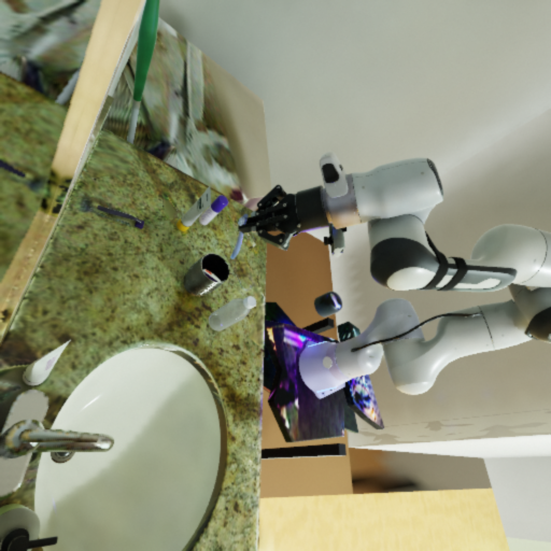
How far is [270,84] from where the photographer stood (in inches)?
69.34

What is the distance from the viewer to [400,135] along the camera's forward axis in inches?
79.45

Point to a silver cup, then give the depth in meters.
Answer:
(210, 262), 0.830 meters

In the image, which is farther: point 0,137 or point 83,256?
point 83,256

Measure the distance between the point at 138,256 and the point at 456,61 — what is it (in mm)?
1856

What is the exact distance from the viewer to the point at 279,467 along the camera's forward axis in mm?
1737

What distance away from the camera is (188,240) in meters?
0.90

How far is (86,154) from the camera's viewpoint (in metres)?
0.69

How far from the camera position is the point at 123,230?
0.78 meters

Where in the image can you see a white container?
[38,372]

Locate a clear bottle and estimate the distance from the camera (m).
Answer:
(227, 311), 0.768 m

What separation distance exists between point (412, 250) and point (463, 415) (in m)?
1.59

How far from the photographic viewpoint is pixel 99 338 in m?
0.66

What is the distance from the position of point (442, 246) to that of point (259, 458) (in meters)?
1.83

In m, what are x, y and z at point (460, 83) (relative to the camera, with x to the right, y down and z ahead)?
(0.995, -1.036, 1.750)

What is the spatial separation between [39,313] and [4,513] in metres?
0.32

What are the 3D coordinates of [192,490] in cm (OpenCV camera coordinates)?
(-18.8, 48.4, 73.2)

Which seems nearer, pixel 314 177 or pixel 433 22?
pixel 433 22

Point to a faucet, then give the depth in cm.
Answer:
(23, 436), 42.7 cm

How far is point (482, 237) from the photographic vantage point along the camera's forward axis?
626 millimetres

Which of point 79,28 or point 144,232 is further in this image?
point 144,232
